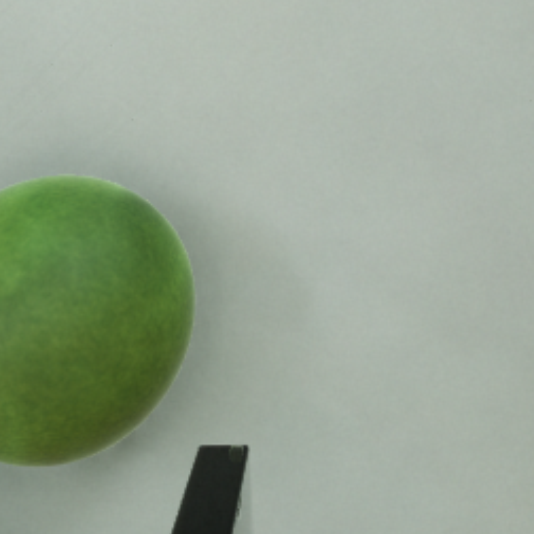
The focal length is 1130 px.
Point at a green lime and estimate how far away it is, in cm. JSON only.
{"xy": [73, 374], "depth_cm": 21.6}
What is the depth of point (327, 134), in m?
0.279
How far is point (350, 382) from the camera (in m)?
0.287
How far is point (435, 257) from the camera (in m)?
0.289
